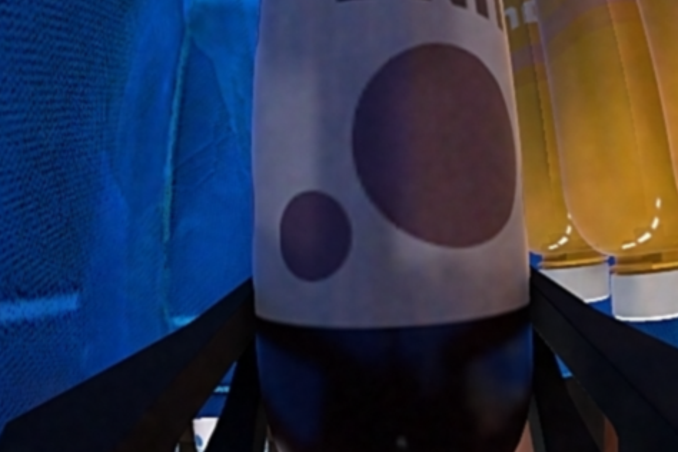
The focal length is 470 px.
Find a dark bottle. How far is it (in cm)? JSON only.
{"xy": [419, 202], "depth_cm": 8.1}
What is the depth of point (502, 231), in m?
0.088
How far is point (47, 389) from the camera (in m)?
0.117
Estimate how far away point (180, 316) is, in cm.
27.7
